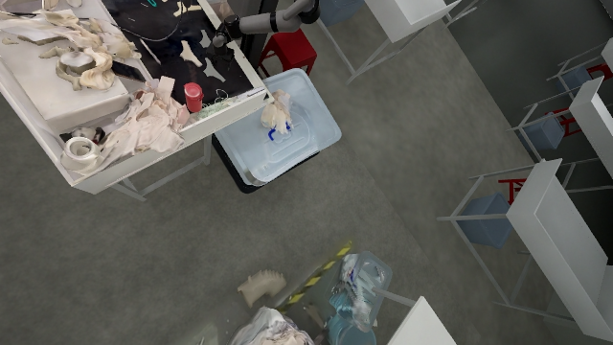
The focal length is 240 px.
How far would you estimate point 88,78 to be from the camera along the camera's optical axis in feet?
2.851

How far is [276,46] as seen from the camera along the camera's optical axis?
1.778 m

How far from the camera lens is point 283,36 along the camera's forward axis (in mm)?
1786

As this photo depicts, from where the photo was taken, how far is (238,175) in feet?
5.206

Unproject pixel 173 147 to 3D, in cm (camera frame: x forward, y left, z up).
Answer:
(93.6, 52.0, 10.0)

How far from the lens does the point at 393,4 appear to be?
1.719m

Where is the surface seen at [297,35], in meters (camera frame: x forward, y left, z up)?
(1.837, 0.070, 1.051)

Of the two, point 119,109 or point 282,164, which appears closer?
point 119,109

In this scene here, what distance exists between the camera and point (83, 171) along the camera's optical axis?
0.820 metres

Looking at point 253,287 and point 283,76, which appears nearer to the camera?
point 283,76

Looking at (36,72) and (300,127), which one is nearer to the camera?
(36,72)

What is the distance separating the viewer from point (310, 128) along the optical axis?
150.5 centimetres

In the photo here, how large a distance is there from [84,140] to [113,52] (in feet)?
1.666

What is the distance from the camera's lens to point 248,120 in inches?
53.59

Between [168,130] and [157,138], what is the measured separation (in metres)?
0.047

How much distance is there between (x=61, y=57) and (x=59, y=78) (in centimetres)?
8.0

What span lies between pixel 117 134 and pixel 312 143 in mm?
955
